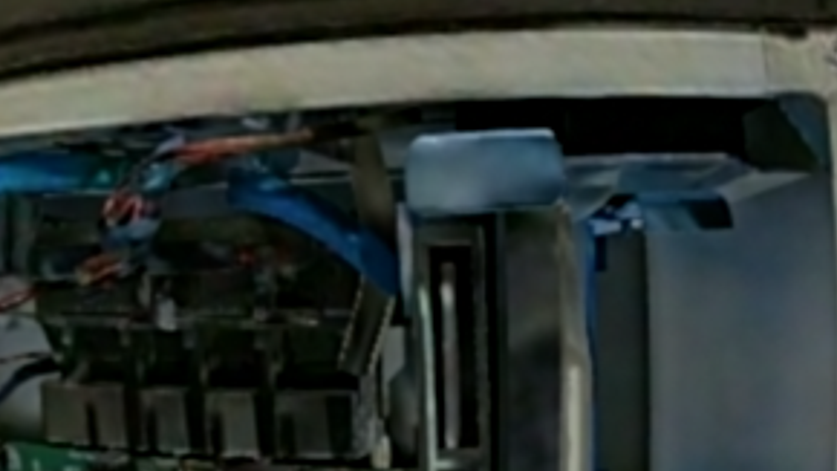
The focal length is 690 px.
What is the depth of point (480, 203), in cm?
6.6
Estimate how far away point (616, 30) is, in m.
0.10
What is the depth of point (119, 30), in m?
0.10
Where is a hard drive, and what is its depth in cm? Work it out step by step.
Pixel: (492, 215)
Edges: (418, 427), (590, 425)
Apparent size = √((590 − 418)² + (427 − 425)²) = 172 px
Physical size ≈ 2.1 cm
Depth = focal length × physical size / apparent size = 690 × 2.1 / 172 = 8.4 cm
